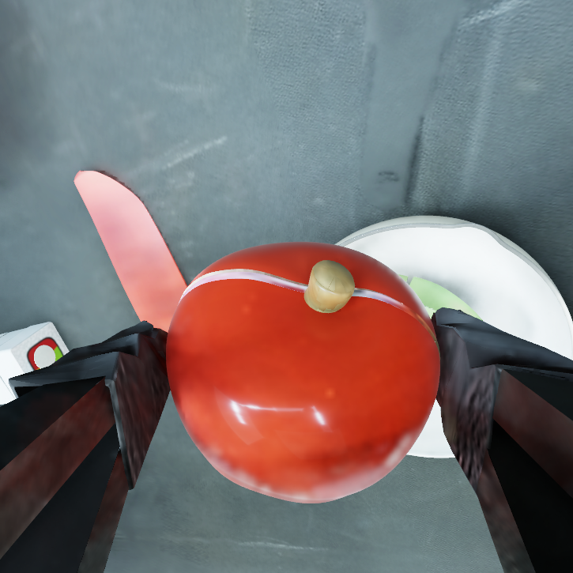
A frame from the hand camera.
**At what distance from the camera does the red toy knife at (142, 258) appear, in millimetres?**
271 mm

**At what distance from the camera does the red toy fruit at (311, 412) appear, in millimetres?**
72 mm

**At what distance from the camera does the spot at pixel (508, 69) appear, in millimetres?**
181 mm

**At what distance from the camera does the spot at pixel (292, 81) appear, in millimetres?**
207 mm

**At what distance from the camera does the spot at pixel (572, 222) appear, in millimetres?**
197 mm

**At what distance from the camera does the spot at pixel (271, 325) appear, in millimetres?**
80 mm

